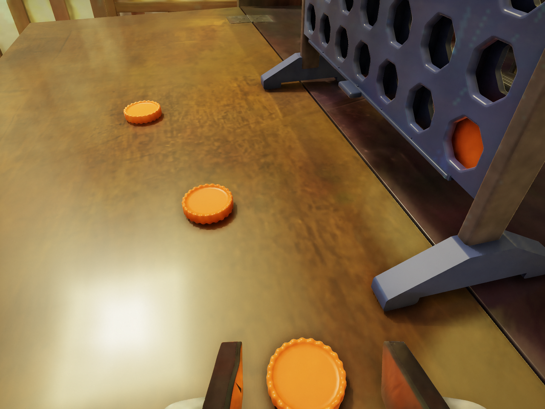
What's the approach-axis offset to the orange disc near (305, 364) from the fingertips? 0.018 m
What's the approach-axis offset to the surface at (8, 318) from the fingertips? 0.043 m
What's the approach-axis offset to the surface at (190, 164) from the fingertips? 0.149 m
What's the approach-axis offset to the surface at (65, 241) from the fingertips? 0.085 m
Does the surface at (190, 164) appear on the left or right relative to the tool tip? Left
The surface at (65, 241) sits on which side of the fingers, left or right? Left
